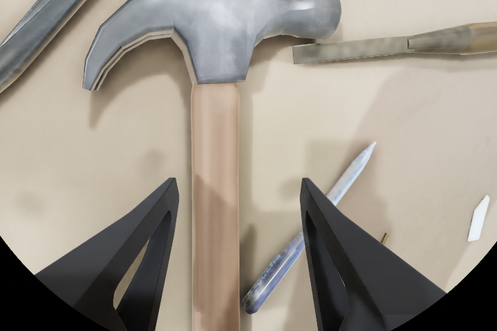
Along the direction of approach, how far does the surface at column 144, row 23 lie ahead of the tips in millimetres?
35

The surface at column 144, row 23 - right of the hand or not? Return a boolean.
false

Looking at this frame, how far are the fingertips from the surface at column 257, row 33 in millimetres?
78

